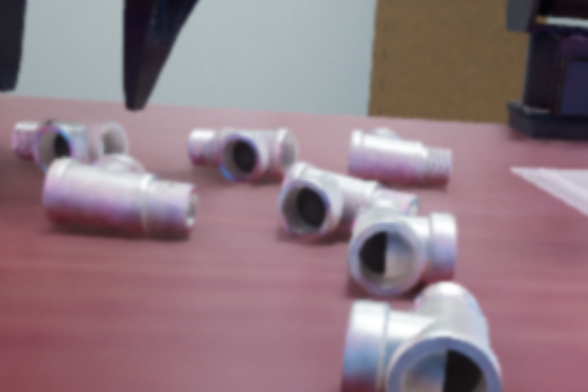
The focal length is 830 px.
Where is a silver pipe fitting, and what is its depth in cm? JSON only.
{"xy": [258, 159], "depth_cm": 40.5}
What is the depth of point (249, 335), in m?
0.23
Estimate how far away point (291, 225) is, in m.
0.33
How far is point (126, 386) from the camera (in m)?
0.20
